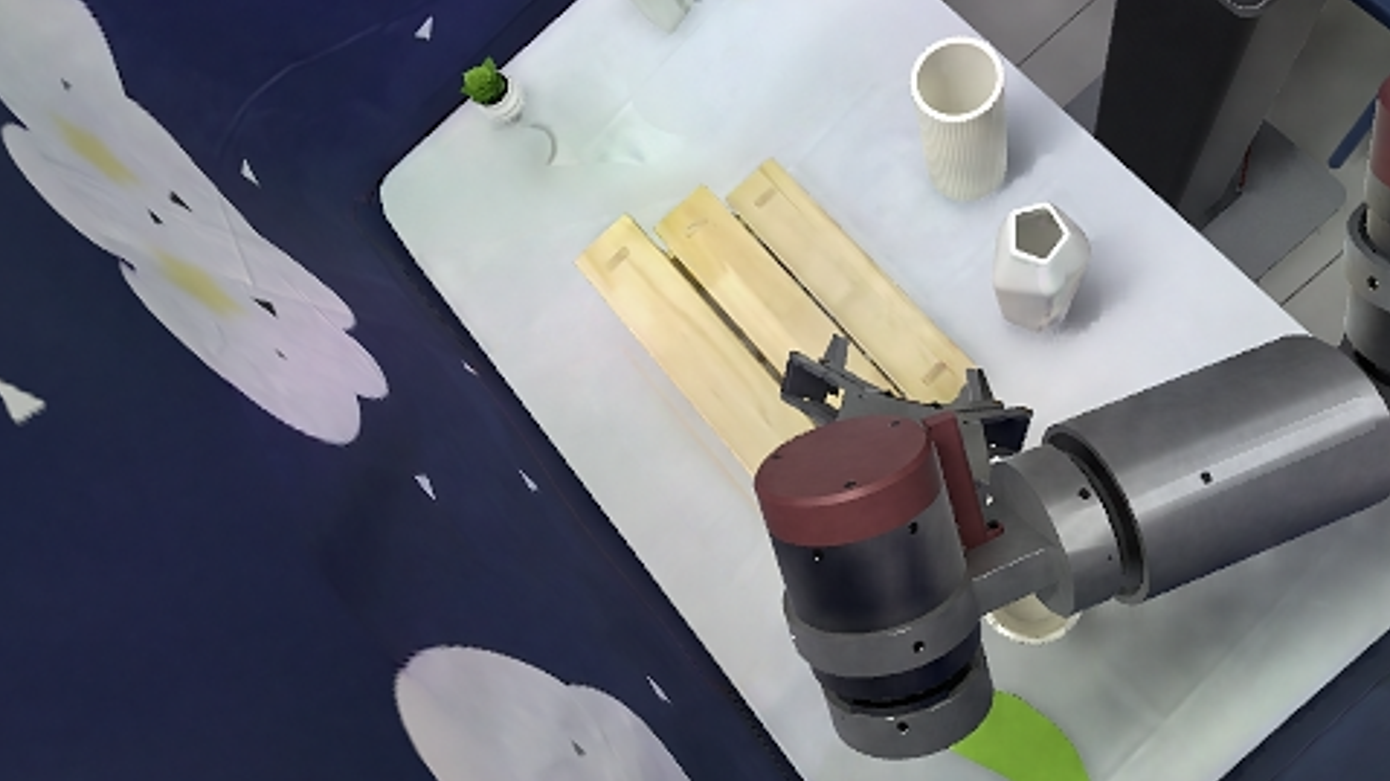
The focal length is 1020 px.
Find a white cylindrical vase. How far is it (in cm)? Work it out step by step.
Location: (970, 169)
Edge pixels: (916, 119), (1006, 119)
Size in pixels = 1006 - 916 = 90 px
Actual size: about 7.9 cm
Distance = focal length * actual size / size in pixels = 1020 * 7.9 / 90 = 89.5 cm
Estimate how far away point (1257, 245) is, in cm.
160.5
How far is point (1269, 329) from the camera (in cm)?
92.3
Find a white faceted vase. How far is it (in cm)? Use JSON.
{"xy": [1043, 277], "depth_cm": 78.6}
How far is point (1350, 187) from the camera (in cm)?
163.6
